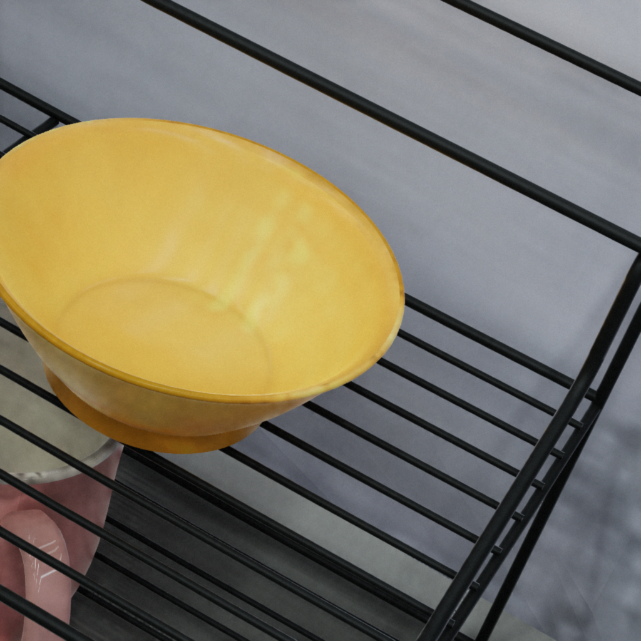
the black wire rack at <630, 285> depth (from camera) (mm) = 473
the yellow-orange bowl at <170, 289> depth from viewpoint (mm) = 564
sensor-to-spot at pixel <477, 456> distance (mm) = 561
the spot at pixel <484, 337> depth value (mm) = 604
the spot at pixel <350, 275> camera distance (mm) = 547
farther from viewpoint the spot at pixel <104, 584> vs the spot at pixel <121, 334> = spot at pixel <104, 584>
